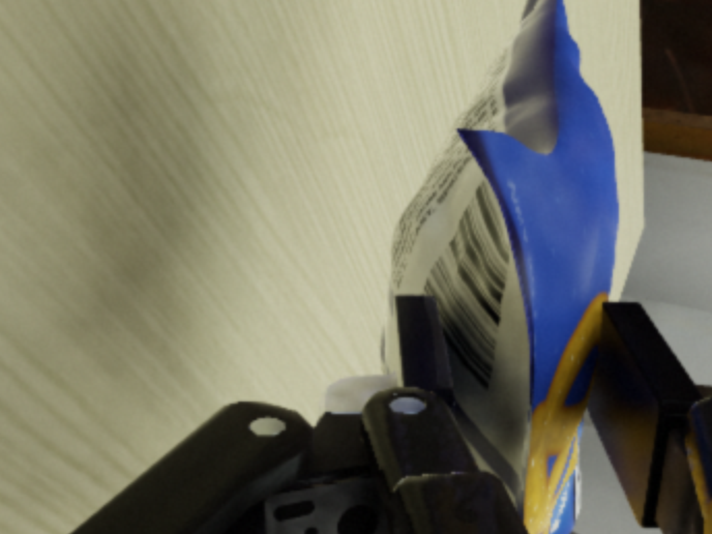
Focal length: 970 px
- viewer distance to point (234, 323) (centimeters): 29.8
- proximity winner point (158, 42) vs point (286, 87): point (158, 42)
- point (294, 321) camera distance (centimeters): 33.4
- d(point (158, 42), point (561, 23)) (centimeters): 10.0
